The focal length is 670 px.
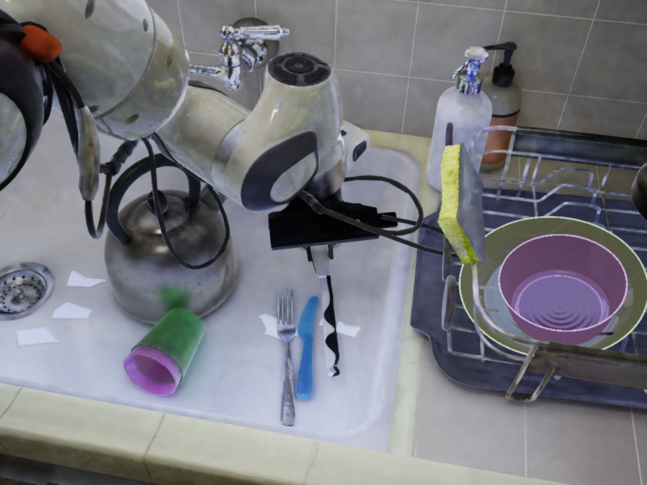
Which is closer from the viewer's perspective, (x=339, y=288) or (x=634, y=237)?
(x=634, y=237)

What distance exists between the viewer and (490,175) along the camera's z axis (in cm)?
93.8

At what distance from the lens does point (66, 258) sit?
3.478 ft

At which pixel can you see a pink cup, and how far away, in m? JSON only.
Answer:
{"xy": [152, 368], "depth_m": 0.911}

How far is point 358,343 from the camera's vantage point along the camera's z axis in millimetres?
951

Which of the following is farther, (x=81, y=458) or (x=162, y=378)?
(x=162, y=378)

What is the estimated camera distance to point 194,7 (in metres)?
0.914

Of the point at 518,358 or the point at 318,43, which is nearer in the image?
the point at 518,358

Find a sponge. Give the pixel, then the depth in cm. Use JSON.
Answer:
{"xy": [464, 194], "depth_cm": 65.2}

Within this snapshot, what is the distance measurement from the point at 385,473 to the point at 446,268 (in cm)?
20.5

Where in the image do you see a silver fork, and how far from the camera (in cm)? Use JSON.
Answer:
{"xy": [289, 415], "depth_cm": 86.9}

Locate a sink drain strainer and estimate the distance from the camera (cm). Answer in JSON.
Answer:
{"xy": [18, 299], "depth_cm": 102.6}

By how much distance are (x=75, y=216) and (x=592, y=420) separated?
0.849 meters

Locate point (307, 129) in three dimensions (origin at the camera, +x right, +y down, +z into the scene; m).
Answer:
(-0.017, -0.122, 0.724)

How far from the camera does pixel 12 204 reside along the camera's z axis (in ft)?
3.725

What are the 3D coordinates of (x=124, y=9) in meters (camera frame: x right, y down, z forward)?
(-0.137, -0.161, 0.460)

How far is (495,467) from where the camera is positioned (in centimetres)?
64.7

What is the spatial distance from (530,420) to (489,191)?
0.329 m

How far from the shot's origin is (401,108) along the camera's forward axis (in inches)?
38.24

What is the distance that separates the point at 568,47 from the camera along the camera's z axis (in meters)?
0.857

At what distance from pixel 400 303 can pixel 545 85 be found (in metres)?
0.366
